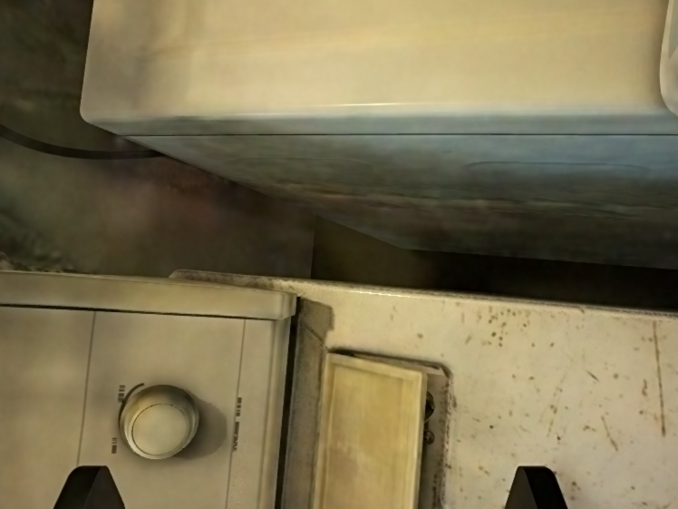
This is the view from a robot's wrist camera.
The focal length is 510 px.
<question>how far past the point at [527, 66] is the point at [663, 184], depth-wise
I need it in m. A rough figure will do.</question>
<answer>0.11</answer>
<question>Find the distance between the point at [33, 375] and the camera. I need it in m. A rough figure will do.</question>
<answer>0.28</answer>
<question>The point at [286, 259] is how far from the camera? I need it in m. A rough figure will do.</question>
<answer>1.27</answer>
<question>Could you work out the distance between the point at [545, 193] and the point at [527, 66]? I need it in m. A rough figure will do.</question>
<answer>0.22</answer>
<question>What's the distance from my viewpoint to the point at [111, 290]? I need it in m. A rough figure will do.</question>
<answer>0.29</answer>
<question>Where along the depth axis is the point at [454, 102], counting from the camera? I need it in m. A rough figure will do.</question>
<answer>0.27</answer>
